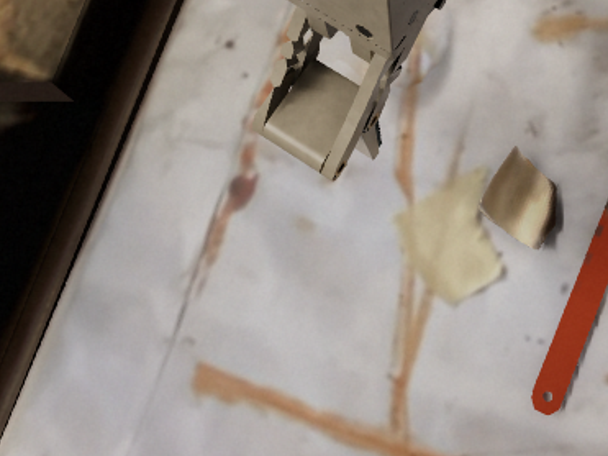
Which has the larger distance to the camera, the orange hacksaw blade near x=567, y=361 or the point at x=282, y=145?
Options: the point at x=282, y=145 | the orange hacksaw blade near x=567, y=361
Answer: the orange hacksaw blade near x=567, y=361
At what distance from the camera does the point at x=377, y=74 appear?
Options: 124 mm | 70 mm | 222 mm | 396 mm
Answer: 222 mm
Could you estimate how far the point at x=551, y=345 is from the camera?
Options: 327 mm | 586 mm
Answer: 327 mm
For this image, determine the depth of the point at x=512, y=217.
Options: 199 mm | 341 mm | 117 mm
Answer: 341 mm
